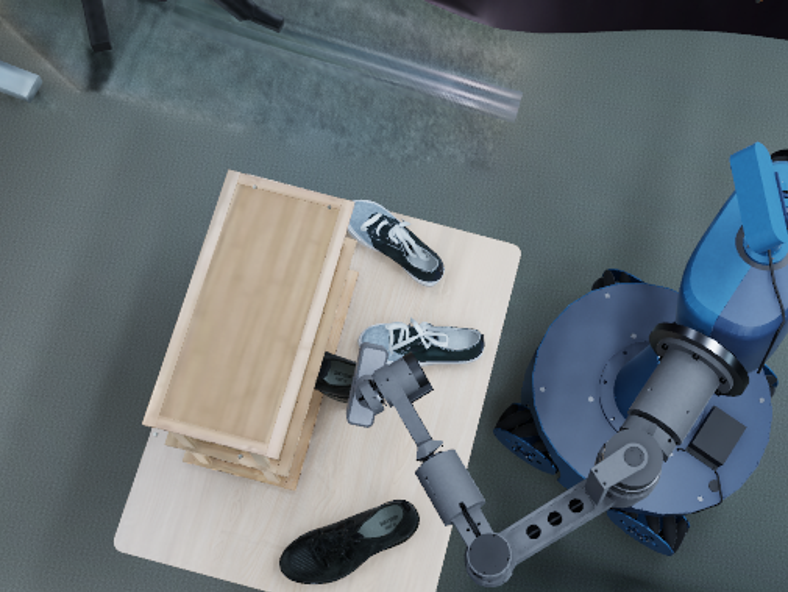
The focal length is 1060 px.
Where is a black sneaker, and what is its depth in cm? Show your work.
Position in the image: (342, 550)
Edges: (281, 571), (419, 520)
Apparent span = √((419 − 281)² + (571 − 520)²) = 147 px
Physical span ≈ 27.4 cm
Depth = focal length × physical span ÷ apparent span = 1060 × 27.4 ÷ 147 = 197.6 cm
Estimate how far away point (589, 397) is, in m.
2.471
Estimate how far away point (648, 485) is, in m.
1.527
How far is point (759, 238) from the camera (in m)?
1.435
